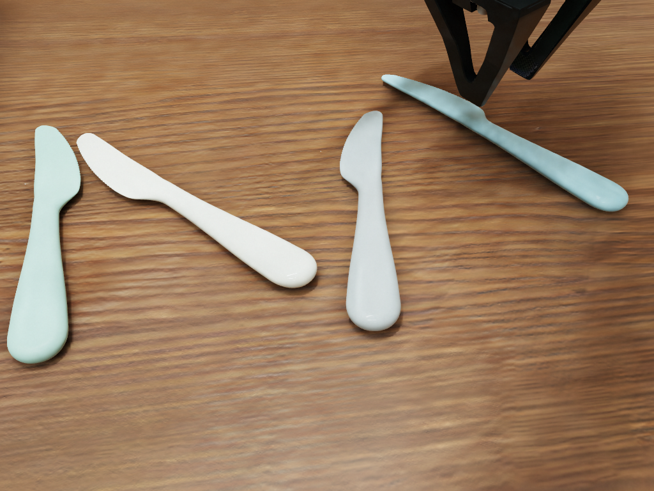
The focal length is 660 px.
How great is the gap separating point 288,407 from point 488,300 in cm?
9.9

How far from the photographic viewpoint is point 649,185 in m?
0.343

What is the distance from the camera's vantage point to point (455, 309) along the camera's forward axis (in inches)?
10.81

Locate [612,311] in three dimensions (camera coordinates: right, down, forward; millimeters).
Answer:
(120, 27, 275)

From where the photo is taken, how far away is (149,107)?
1.298 feet

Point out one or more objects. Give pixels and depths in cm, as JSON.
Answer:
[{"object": "white plastic knife", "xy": [281, 253], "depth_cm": 28.5}, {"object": "mint green plastic knife", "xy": [59, 165], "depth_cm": 33.9}]

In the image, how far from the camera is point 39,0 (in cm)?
51.8

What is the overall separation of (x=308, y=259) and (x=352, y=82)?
18.1cm

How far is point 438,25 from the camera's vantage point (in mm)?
323

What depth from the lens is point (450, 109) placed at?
38.6 centimetres

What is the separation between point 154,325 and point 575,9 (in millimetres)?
243

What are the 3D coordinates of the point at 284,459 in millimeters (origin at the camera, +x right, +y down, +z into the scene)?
(-14, 72, 221)

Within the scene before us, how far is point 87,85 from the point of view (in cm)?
41.5

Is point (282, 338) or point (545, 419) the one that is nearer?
point (545, 419)

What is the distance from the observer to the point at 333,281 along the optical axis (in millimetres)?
286

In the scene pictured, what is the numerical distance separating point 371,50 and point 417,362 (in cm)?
27.6

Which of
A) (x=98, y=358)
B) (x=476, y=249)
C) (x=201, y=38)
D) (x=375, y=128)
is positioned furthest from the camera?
(x=201, y=38)

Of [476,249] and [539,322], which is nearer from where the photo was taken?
[539,322]
